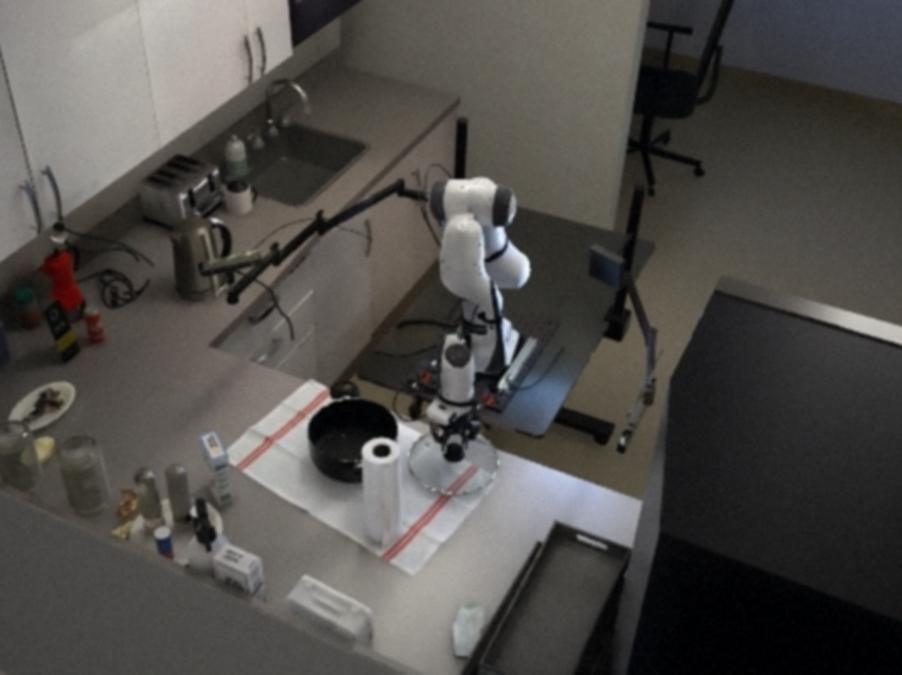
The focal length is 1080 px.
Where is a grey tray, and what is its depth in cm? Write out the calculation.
Pixel: (581, 601)
Endpoints: (517, 592), (598, 632)
Size in the image = √((598 − 517)² + (632 − 592)²) = 90 px
True size ≈ 20.7 cm
Distance = focal length × true size / size in the image = 1080 × 20.7 / 90 = 248.4 cm
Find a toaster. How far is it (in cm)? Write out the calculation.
Pixel: (171, 193)
Endpoints: (142, 202), (219, 176)
Size in the image = √((219 − 142)² + (202 − 176)²) = 81 px
True size ≈ 28.1 cm
Distance = focal length × true size / size in the image = 1080 × 28.1 / 81 = 374.7 cm
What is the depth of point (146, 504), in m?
2.650
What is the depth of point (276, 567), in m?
2.671
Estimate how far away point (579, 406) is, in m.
4.424
